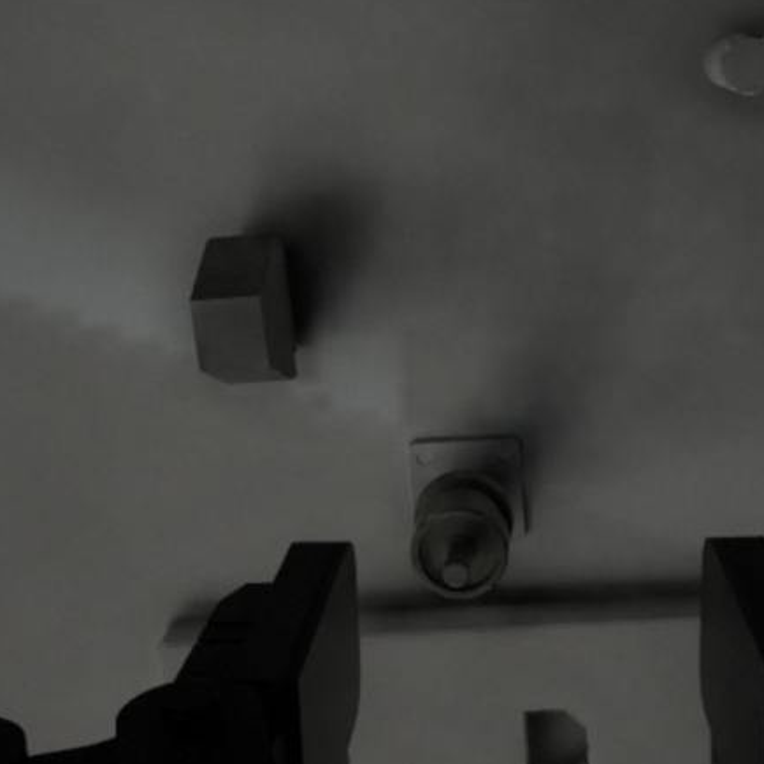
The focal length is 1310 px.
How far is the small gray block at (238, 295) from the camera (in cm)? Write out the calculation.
Real size ≈ 2.1 cm
Endpoints: (231, 235), (250, 382)
Apparent size = √((250 − 231)² + (382 − 235)²) = 148 px
Depth = focal length × real size ÷ apparent size = 1310 × 2.1 ÷ 148 = 18.6 cm
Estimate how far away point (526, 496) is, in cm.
20.7
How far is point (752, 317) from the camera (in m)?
0.199
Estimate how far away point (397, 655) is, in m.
0.206
